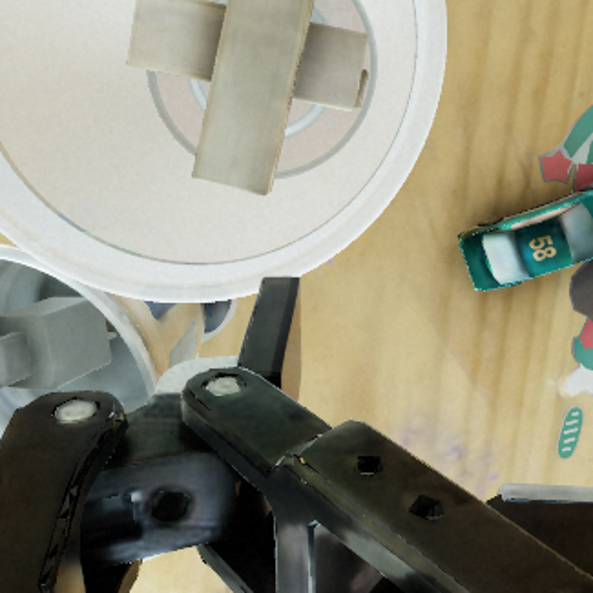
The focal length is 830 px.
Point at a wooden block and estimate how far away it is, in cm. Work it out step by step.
Pixel: (234, 108)
Edge pixels: (215, 58), (297, 76)
Apparent size = sqrt((297 - 215)**2 + (76 - 58)**2) = 84 px
Actual size ~ 2.6 cm
Distance = focal length * actual size / apparent size = 830 * 2.6 / 84 = 25.7 cm
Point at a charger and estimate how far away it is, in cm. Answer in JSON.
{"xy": [42, 336], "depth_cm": 28.1}
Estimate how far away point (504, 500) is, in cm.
9.6
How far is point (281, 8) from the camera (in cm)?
25.4
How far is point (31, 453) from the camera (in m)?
0.098
